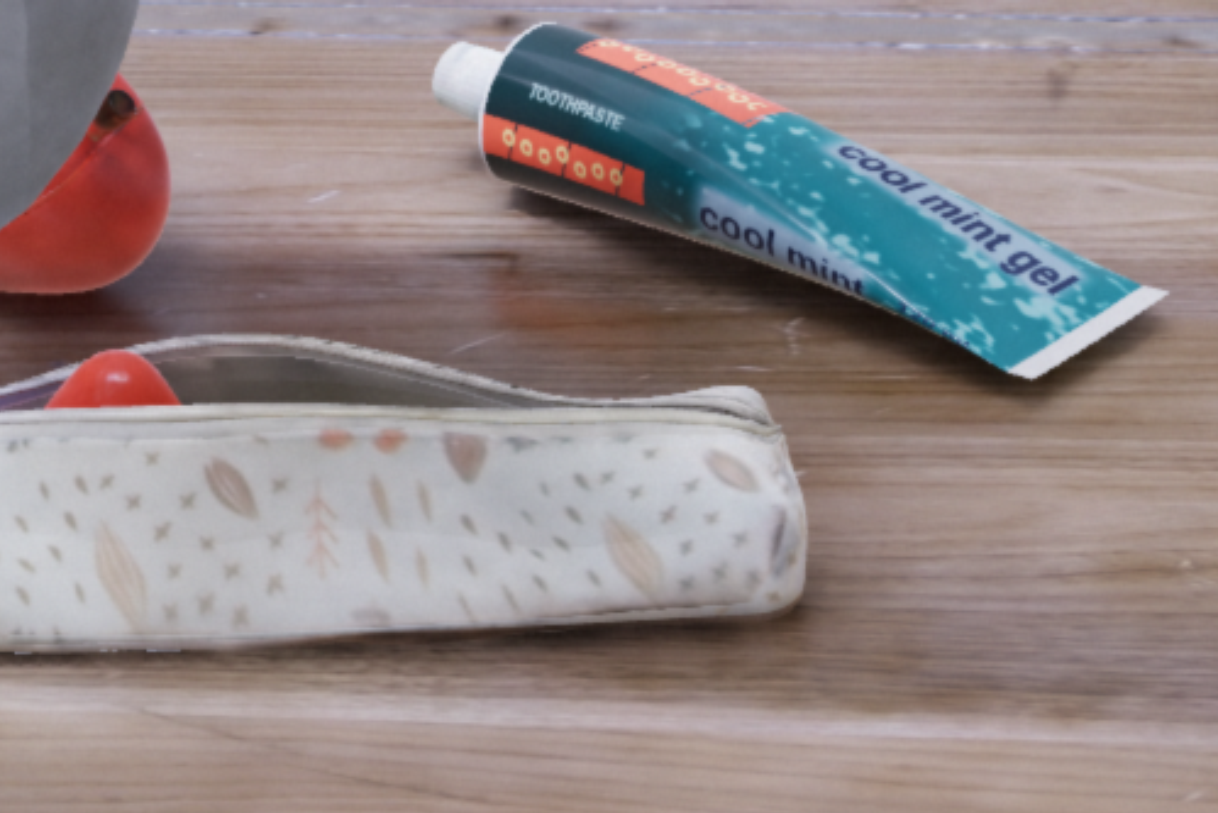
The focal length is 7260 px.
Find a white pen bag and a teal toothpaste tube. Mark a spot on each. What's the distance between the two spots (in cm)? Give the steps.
White pen bag: pixel (250, 460), depth ≈ 150.2 cm
Teal toothpaste tube: pixel (560, 133), depth ≈ 167.6 cm
Difference across the image ≈ 10.2 cm
Depth difference = 167.6 − 150.2 = 17.4 cm
Distance = √(difference across the image² + depth difference²) = √(10.2² + 17.4²) = 20.2 cm
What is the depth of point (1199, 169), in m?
1.719
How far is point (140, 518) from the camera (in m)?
1.501
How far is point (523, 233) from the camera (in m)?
1.691
